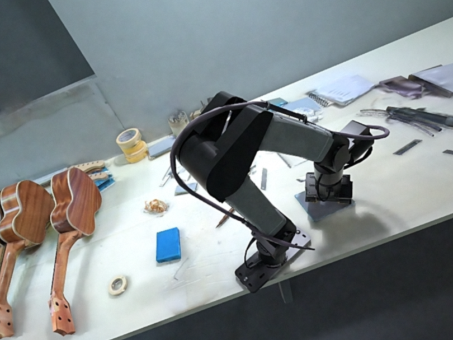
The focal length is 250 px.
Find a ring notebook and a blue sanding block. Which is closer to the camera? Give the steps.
Ring notebook: pixel (359, 85), depth: about 95.0 cm
Blue sanding block: pixel (169, 243), depth: about 73.0 cm
Depths: 73.0 < 95.0
Closer to the camera: blue sanding block
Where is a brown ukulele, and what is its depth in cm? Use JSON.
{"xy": [75, 223], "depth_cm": 79.1}
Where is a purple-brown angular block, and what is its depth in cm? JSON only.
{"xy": [399, 82], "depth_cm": 90.0}
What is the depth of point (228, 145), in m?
0.301
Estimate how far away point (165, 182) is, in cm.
93.7
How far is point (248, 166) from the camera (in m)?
0.334
